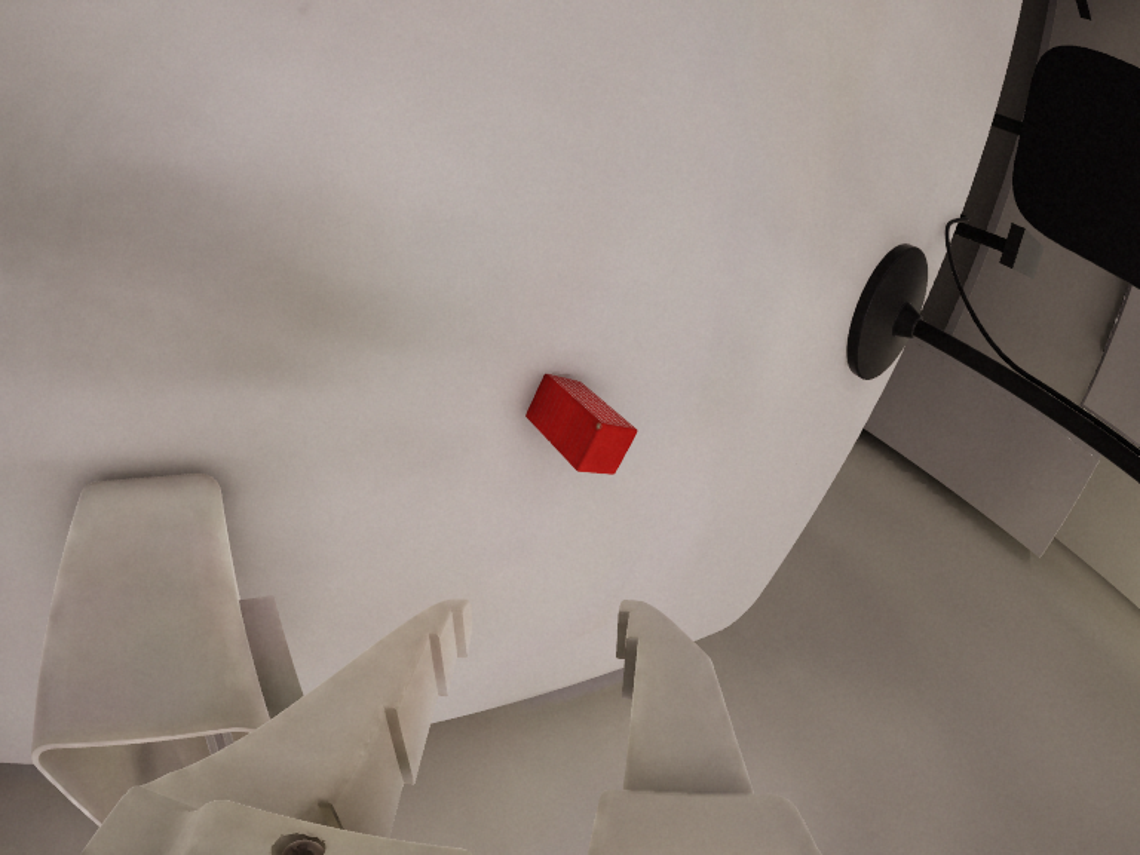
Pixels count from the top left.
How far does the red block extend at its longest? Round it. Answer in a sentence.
From one end to the other, the red block is roughly 4 cm.

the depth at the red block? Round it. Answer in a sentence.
The depth of the red block is 20 cm.

